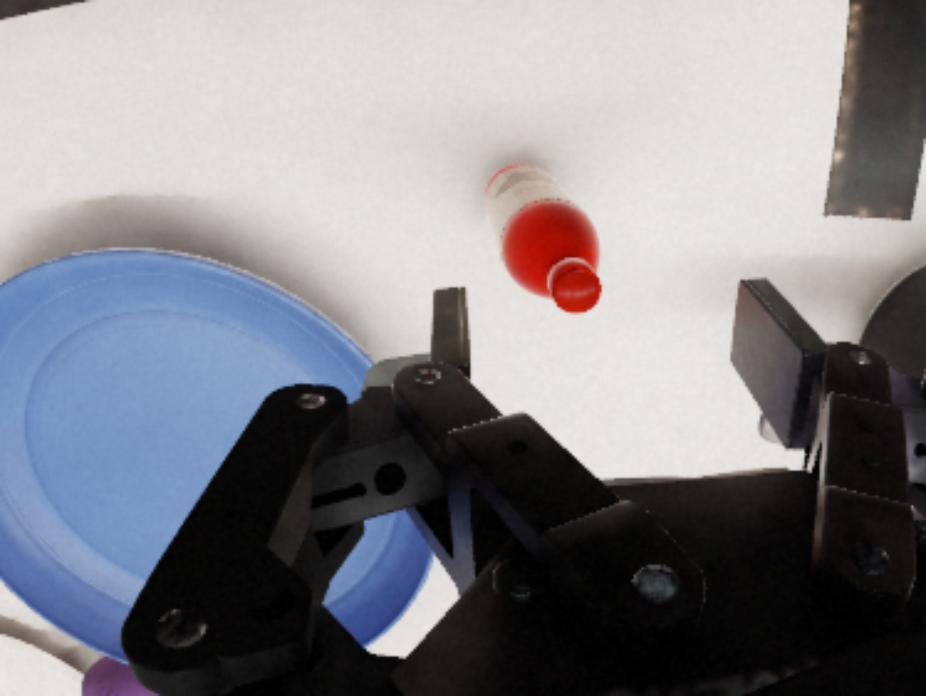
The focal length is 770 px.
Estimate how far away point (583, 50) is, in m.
0.279
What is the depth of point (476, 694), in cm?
7.0
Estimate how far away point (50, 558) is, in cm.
36.5
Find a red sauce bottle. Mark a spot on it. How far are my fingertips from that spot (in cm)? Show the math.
Where the fingertips would meet: at (604, 307), depth ~ 17.2 cm
Red sauce bottle: at (538, 241), depth ~ 23.3 cm
Ahead = object depth - fingertip depth = 23.3 - 17.2 = 6.1 cm
Right of the fingertips ~ -1.1 cm
Down from the fingertips ~ -2.3 cm
Total distance = sqrt(ahead**2 + right**2 + down**2) = sqrt(6.1**2 + (-1.1)**2 + (-2.3)**2) = 6.6 cm
